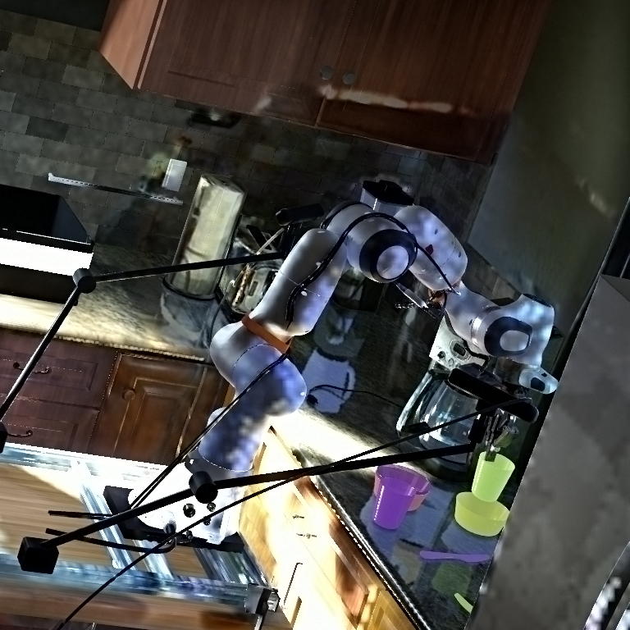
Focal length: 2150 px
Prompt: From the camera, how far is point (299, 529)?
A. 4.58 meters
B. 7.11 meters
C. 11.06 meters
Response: A

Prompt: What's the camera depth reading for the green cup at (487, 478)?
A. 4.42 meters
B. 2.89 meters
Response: A

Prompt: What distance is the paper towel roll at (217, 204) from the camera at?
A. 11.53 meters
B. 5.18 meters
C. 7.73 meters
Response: B

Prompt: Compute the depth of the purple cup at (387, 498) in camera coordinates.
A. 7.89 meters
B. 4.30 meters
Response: B

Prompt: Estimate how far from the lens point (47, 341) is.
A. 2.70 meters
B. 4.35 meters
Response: B

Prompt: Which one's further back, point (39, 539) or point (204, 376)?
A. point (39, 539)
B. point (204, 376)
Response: B

